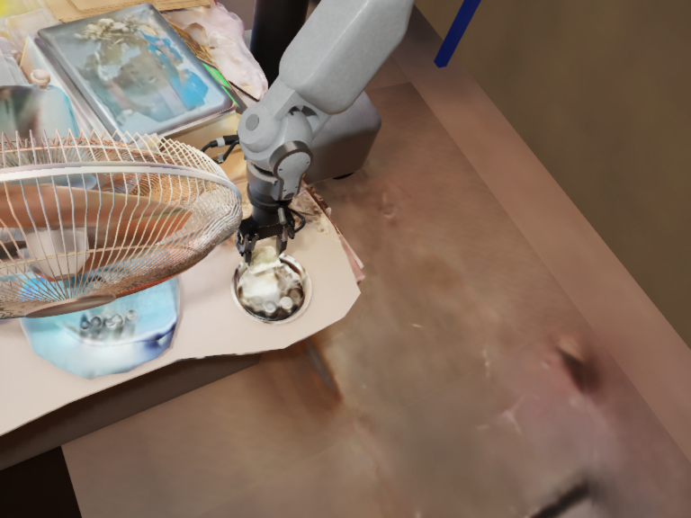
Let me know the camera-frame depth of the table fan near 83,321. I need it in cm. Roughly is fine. Approx. 83 cm.
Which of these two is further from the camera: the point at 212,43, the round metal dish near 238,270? The point at 212,43.
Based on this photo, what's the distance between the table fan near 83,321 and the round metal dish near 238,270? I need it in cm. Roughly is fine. Approx. 27 cm.
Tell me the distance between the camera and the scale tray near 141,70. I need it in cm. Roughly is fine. Approx. 101 cm.
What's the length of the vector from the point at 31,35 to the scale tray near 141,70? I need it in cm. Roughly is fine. Approx. 21 cm.
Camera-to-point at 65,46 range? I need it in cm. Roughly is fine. Approx. 100 cm.
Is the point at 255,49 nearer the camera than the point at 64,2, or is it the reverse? The point at 64,2.
